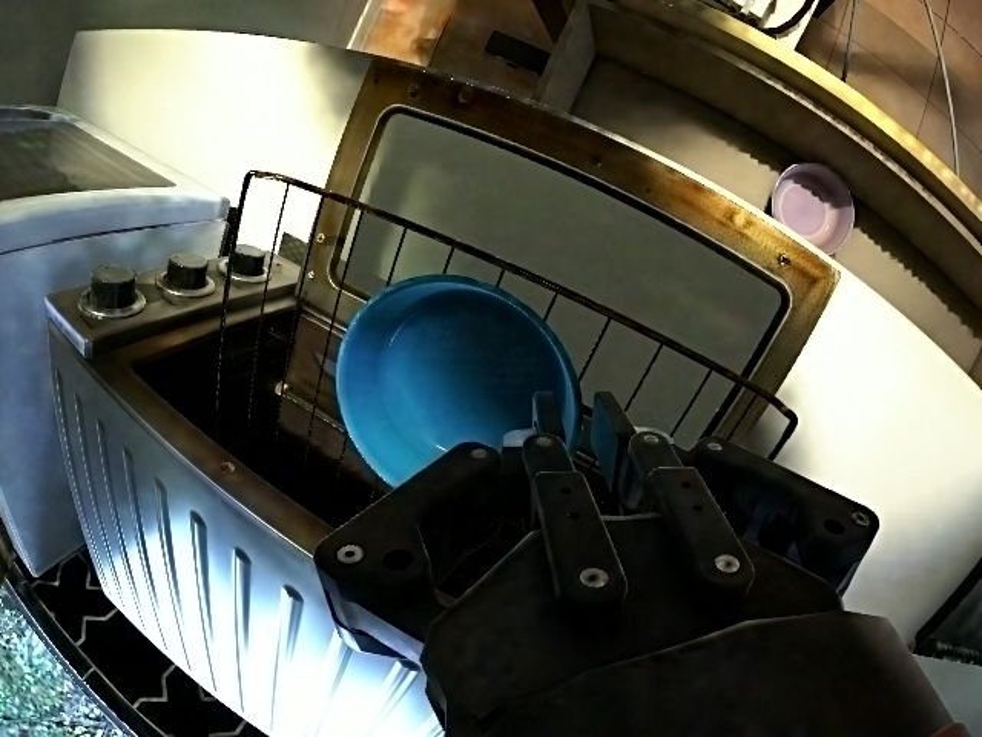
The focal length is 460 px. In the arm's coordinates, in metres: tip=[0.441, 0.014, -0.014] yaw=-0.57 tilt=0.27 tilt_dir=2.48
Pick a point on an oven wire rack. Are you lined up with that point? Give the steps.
Oven wire rack: pixel (669, 343)
Spot straight below the gripper: (573, 403)
Offset right in the picture ≈ 0.039 m
Offset up in the picture ≈ 0.020 m
Picture right, in the arm's axes = (cos(yaw), sin(yaw)) = (cos(-0.57), sin(-0.57)) = (0.842, -0.540)
Picture up, in the arm's axes = (-sin(yaw), cos(yaw)) = (0.540, 0.842)
Move = offset right × picture right + offset up × picture up = 0.039 × (0.842, -0.540) + 0.020 × (0.540, 0.842) = (0.044, -0.004) m
Goal = tip + move = (0.441, 0.014) + (0.044, -0.004) = (0.485, 0.010) m
Distance to move = √(0.044² + (-0.004)²) = 0.044 m
Lined up (within 0.02 m)? 0.044 ≥ 0.02, so no
